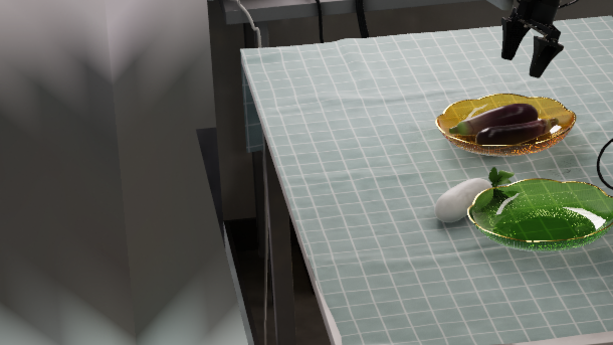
Which one's nearer, pixel [285, 103] or pixel [538, 317]?
A) pixel [285, 103]
B) pixel [538, 317]
B
Which one's nearer, pixel [423, 329] or the purple eggplant at [486, 134]?
A) pixel [423, 329]
B) the purple eggplant at [486, 134]
A
Which one's nearer, pixel [610, 5] or the green plate at [535, 227]?
A) pixel [610, 5]
B) the green plate at [535, 227]
B
Tell me if pixel [402, 146] is nearer to the camera than 3 metres.
A) No
B) Yes
A
Distance, pixel [538, 317] to the purple eggplant at [486, 134]?
A) 0.20 metres
B) 1.14 metres
C) 0.63 metres
D) 0.35 metres
C
how far away is pixel [470, 192] from the camera in this shot
A) 7.62 metres
B) 3.82 metres
B
What is the direct line distance between pixel [470, 192] and the green plate at [535, 227]?
A) 0.13 metres
B) 0.06 metres
A
Give me the depth of pixel [412, 281].
A) 3.62 metres
B) 5.92 metres
C) 9.68 metres
A
